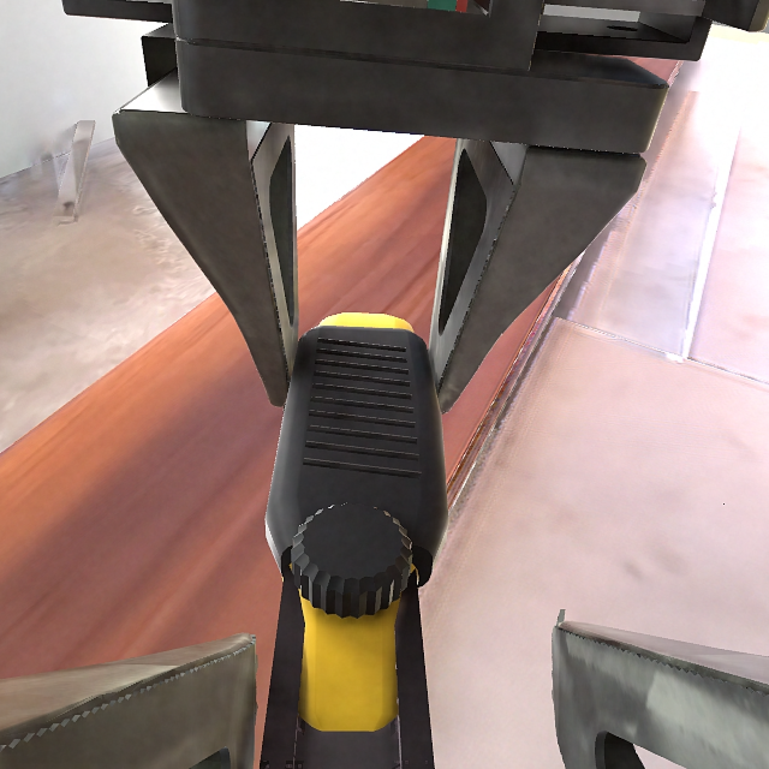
> Exercise: find the lateral displacement from the fingertips to the spot at pixel (x=663, y=764).
87 mm to the right
> how far r the fingers from the spot at pixel (x=499, y=393)
241 mm
> How do I reposition the tool tip sideways and up or down so it's aimed at the spot at pixel (x=334, y=249)?
36 mm to the left, then 107 mm up
> In the image seen by the wrist camera, must the arm shift upward or downward to aim at the spot at pixel (x=663, y=764)?
Down
> 140 mm forward along the gripper axis — would that still leave it short of the spot at pixel (x=334, y=249)? Answer yes or no.
Yes
